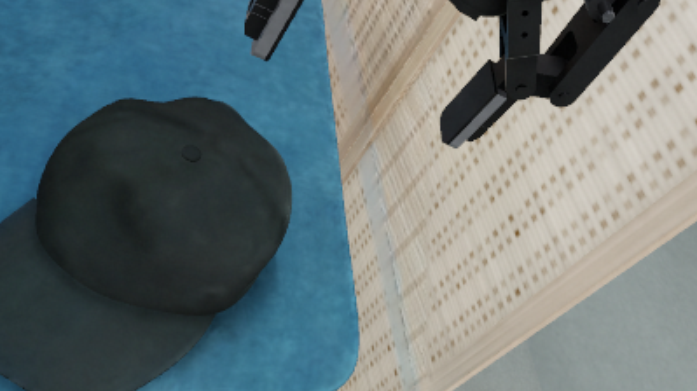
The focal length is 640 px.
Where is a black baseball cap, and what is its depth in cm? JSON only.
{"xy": [200, 185], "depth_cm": 46.5}
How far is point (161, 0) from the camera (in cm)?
68.1
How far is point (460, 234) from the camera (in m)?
0.876
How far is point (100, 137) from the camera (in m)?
0.462
